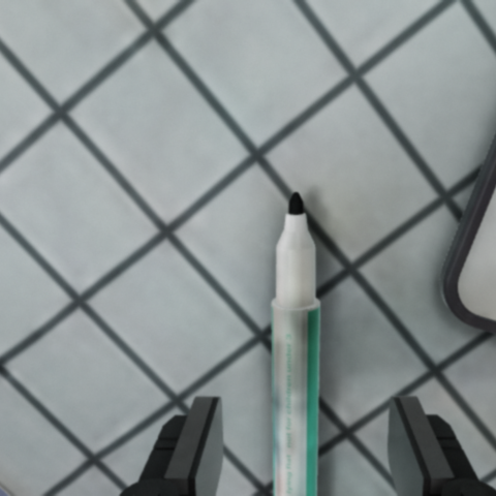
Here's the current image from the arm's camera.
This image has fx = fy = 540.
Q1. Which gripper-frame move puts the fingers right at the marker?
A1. left: 0.2cm, up: 2.6cm, forward: 2.2cm

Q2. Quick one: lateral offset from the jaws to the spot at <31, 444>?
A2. left: 9.6cm

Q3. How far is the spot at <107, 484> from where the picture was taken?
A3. 19.4cm

